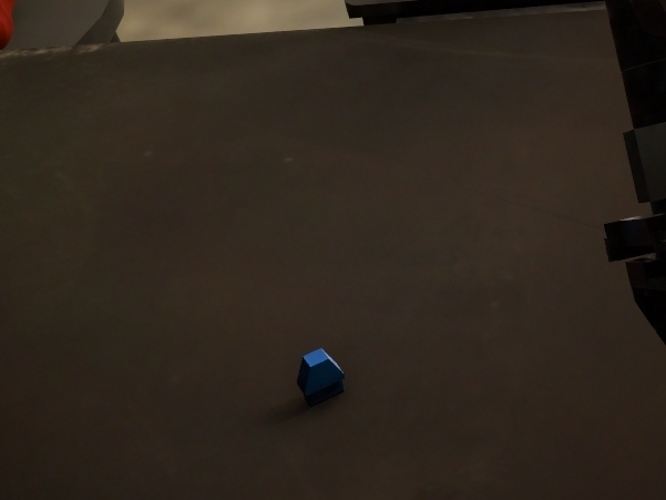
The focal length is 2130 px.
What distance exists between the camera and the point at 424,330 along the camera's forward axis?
103.7cm

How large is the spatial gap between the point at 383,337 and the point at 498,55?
0.230m

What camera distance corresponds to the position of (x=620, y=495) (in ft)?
3.073

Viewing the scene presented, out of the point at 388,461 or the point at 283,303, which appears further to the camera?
the point at 283,303

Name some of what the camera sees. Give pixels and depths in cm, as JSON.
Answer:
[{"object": "blue upright block", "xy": [313, 379], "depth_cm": 99.8}]

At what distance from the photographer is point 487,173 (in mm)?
1120

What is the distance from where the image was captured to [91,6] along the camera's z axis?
1857 millimetres

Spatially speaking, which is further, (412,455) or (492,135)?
(492,135)

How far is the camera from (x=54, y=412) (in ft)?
3.401

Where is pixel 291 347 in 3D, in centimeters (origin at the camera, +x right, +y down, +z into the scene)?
(-2.0, 4.8, 104.4)

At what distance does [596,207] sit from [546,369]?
11.8cm

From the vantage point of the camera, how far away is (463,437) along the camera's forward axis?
97.9cm

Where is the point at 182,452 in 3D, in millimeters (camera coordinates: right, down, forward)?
(-71, 96, 1001)

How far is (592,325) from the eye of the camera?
1.020 metres

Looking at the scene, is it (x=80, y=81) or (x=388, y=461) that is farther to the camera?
(x=80, y=81)

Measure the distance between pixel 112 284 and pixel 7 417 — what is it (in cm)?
10.0

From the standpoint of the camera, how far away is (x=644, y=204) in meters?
1.080

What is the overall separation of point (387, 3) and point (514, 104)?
118mm
